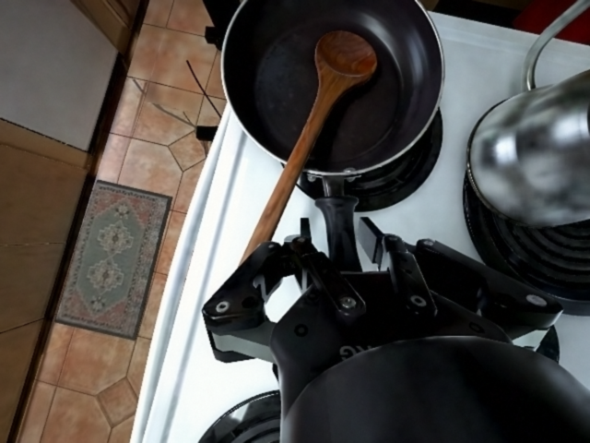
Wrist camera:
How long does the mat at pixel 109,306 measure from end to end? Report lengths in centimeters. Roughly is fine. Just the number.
82
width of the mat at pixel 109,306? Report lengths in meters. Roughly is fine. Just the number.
0.46
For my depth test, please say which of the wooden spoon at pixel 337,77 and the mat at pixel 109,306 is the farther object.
mat
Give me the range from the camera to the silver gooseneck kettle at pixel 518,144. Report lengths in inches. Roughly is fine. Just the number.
7
